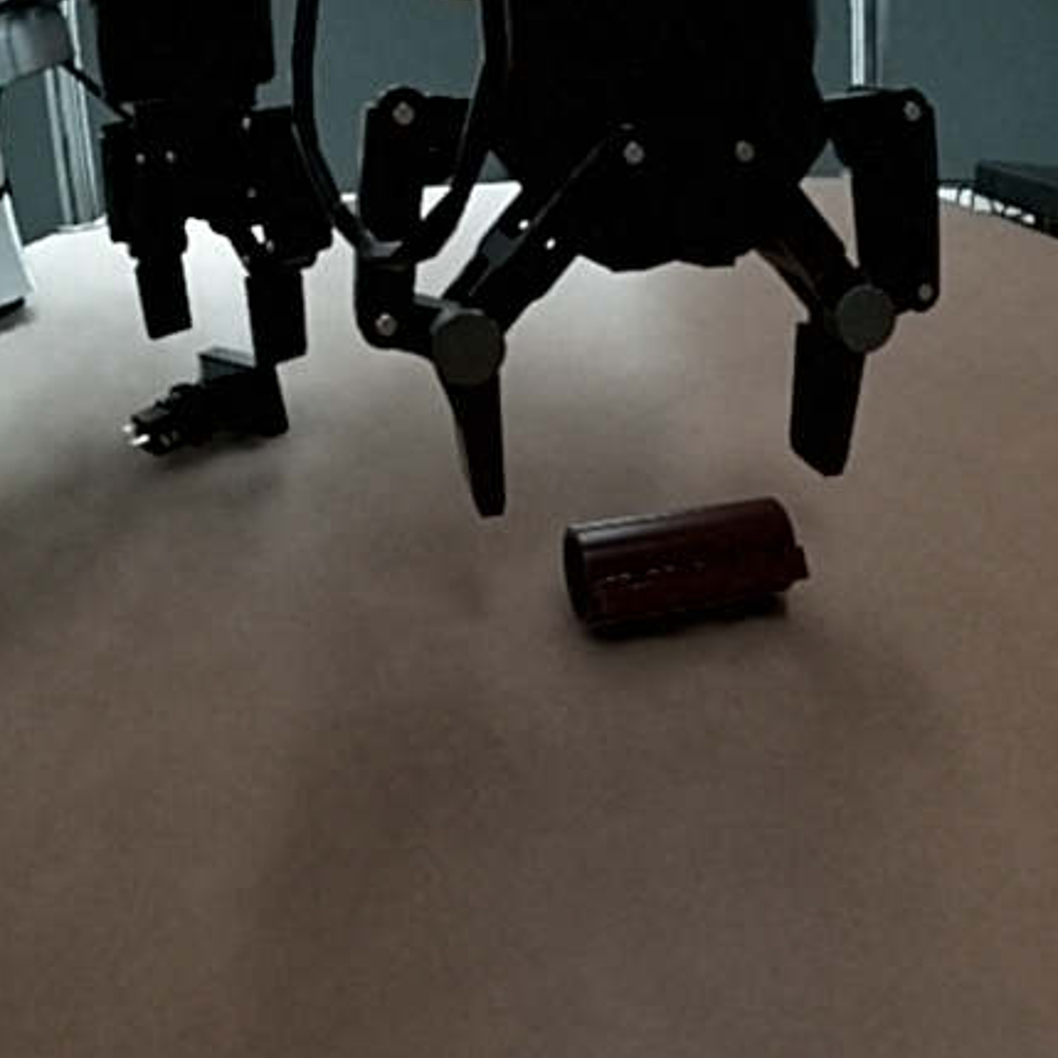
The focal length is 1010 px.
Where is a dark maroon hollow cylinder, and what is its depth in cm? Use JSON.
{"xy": [733, 551], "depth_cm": 26.9}
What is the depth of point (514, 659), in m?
0.265
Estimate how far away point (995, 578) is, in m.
0.287
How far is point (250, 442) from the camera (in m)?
0.429
